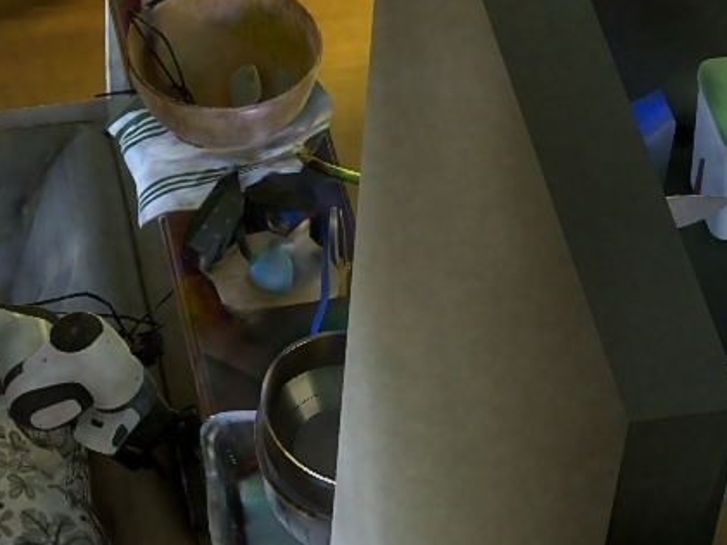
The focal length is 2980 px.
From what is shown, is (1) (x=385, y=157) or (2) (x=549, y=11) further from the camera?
(1) (x=385, y=157)

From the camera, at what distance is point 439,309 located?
272.0cm

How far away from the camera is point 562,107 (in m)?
2.33

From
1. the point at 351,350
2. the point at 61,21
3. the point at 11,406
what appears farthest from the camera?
the point at 61,21

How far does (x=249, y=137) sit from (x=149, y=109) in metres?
0.14

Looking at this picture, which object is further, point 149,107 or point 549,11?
point 149,107

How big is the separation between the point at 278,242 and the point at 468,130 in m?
1.52

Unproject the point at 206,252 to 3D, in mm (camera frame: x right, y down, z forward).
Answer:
(-209, -26, 3966)

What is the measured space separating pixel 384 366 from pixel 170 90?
49.23 inches

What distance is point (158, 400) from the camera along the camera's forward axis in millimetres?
4052

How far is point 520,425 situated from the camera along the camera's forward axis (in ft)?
8.06

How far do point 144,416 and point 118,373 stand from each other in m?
0.10

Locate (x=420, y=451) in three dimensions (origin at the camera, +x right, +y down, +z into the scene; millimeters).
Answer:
(55, 173, 2890)

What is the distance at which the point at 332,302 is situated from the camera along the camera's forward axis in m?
3.98

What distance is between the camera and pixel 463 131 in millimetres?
2532

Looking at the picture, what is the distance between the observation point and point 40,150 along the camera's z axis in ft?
15.14

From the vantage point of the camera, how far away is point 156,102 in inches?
158.99
